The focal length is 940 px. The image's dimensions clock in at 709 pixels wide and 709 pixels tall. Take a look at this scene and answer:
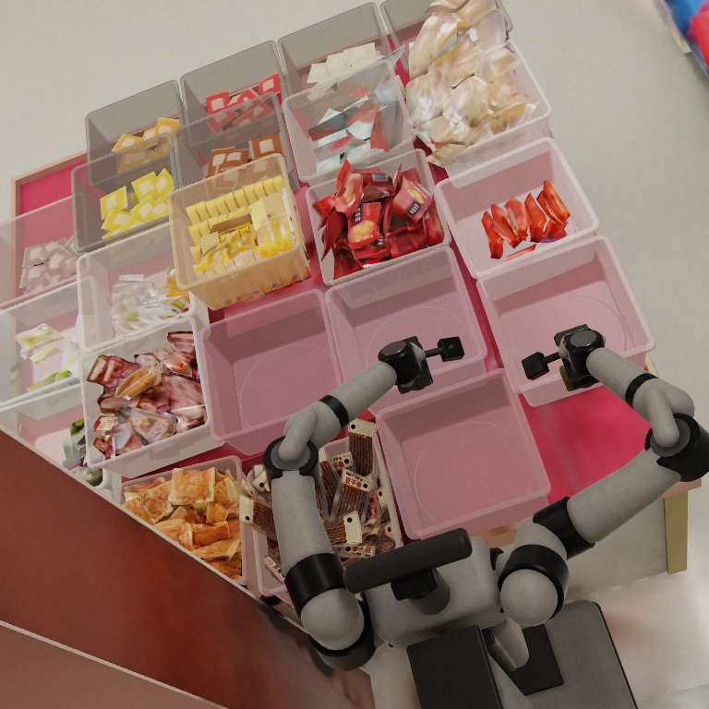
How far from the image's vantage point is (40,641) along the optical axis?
3.696ft

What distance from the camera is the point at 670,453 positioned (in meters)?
1.371

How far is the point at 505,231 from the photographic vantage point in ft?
7.402

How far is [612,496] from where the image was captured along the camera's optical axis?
1408 millimetres

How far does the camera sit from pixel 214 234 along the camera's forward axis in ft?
6.899

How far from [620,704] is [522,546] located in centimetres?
101.0

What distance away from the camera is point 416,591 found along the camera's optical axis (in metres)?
1.247

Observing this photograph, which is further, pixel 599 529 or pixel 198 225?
pixel 198 225

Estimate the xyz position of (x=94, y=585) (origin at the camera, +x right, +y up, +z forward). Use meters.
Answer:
(-0.355, -0.316, 1.278)

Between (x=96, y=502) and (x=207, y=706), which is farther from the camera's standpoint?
(x=207, y=706)

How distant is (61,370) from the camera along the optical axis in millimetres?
2440

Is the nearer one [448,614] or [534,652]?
[448,614]

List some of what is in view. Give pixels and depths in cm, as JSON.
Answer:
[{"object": "brown snack packet", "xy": [354, 498], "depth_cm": 190.9}, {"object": "wrapped snack", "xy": [137, 385], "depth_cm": 212.0}, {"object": "wrapped yellow bar", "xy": [263, 228], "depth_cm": 206.8}]

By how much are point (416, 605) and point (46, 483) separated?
0.530m

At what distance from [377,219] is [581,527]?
2.933 ft

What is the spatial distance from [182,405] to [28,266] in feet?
2.815

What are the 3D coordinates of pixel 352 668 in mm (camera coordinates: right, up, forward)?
(-3, -469, 1397)

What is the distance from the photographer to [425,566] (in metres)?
1.247
